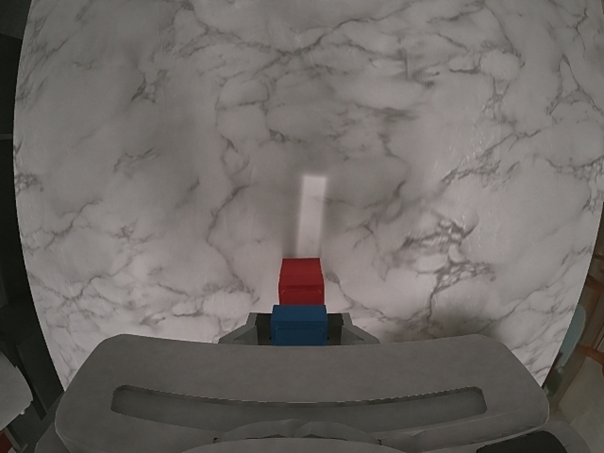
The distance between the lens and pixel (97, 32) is 8 inches.
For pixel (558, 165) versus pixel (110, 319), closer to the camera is pixel (558, 165).
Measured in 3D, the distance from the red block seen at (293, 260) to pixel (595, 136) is 14 inches.
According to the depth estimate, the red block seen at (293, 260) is 10 inches from the camera.
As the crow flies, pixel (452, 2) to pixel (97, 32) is 13 inches.
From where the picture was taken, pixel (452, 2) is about 8 inches away.
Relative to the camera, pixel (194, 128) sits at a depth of 9 inches.
